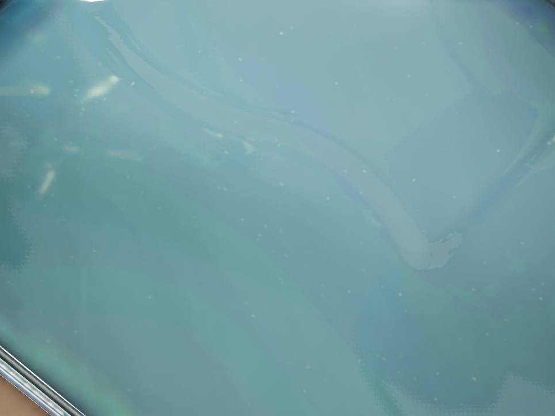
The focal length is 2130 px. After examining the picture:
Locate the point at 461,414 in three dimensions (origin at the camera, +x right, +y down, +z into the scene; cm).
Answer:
(4.6, 5.2, 53.6)

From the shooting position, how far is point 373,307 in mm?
546

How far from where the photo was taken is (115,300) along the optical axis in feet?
1.799

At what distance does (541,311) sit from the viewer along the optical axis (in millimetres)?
545

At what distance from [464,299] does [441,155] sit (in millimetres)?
40

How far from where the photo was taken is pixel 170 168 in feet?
1.840

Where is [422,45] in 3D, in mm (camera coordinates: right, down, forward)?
(39, -44, 571)

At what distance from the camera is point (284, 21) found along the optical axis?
57.4 centimetres

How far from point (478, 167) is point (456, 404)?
6.4 cm

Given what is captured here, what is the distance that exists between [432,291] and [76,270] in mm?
92

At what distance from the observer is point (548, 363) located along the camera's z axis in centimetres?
54.0

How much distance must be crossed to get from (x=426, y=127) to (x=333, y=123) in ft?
0.081

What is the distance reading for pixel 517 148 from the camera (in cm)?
56.0

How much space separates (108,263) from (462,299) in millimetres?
92

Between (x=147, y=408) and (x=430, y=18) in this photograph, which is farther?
(x=430, y=18)

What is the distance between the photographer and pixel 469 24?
22.54 inches

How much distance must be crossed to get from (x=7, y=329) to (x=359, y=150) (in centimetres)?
10.3

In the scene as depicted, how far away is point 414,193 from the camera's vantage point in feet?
1.823

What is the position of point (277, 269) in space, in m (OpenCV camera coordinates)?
(0.000, 0.016, 0.550)
